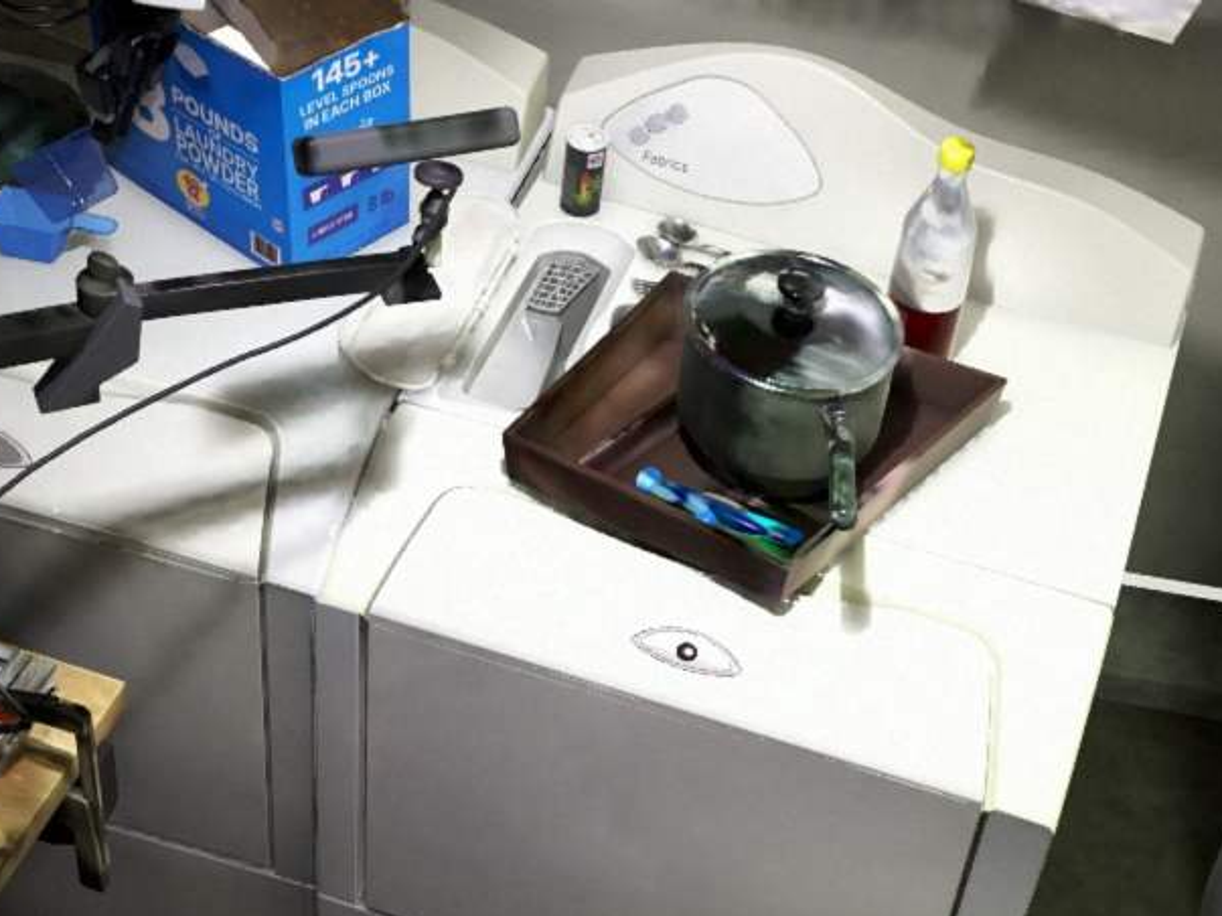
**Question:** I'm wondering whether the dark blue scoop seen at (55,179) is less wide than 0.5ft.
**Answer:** Yes.

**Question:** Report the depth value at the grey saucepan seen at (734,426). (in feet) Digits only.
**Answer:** 6.4

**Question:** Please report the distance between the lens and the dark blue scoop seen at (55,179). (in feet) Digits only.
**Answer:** 6.8

